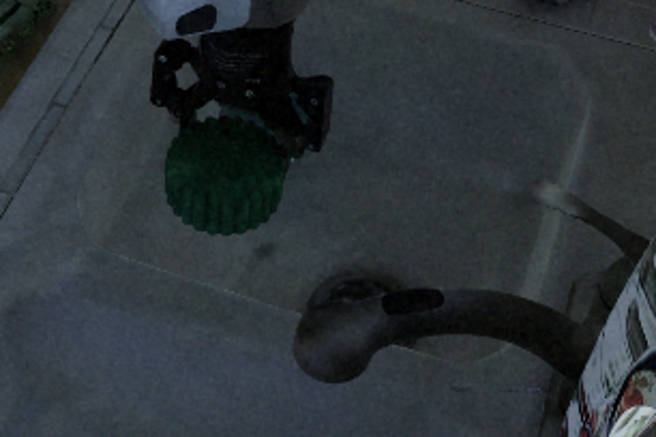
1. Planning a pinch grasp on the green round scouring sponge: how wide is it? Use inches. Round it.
~4 in
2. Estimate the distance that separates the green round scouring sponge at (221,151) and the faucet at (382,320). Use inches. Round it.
~10 in
